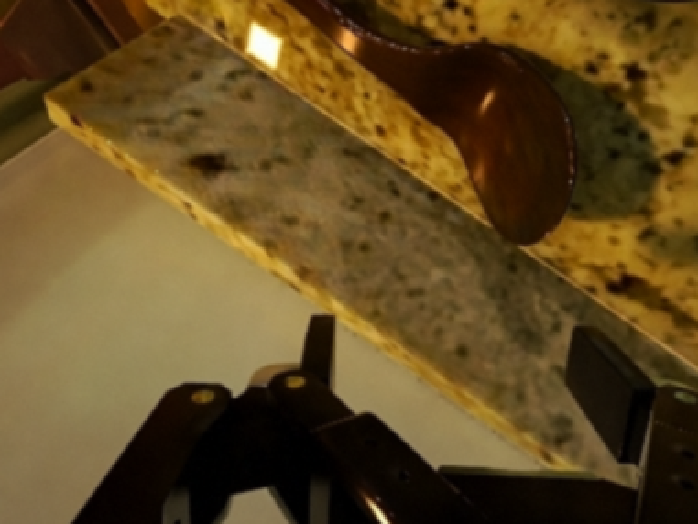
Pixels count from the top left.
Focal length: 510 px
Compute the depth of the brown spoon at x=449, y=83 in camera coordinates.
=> ~23.2 cm.
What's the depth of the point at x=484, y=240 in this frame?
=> ~29.6 cm.
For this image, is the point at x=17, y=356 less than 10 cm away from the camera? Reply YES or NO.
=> NO.
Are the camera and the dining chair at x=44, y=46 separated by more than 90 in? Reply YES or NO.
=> NO.
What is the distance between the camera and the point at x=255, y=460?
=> ~11.1 cm.
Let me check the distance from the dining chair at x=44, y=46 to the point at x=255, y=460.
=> ~134.0 cm.
